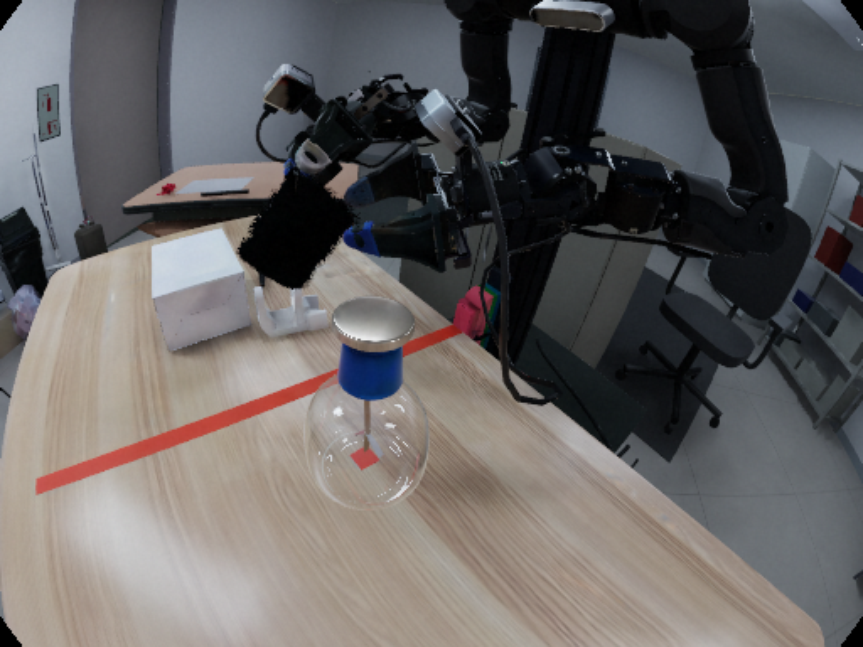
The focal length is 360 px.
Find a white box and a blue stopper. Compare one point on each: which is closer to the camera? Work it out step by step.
White box: pixel (208, 299), depth ≈ 35.5 cm
Blue stopper: pixel (364, 356), depth ≈ 19.2 cm
Comparison: 19.2 < 35.5
Answer: blue stopper
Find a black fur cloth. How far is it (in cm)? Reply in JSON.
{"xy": [285, 255], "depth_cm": 30.0}
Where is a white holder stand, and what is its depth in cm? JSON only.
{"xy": [285, 324], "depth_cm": 40.6}
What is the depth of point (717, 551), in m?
0.227
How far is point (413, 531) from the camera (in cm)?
24.6
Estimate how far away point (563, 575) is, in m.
0.222
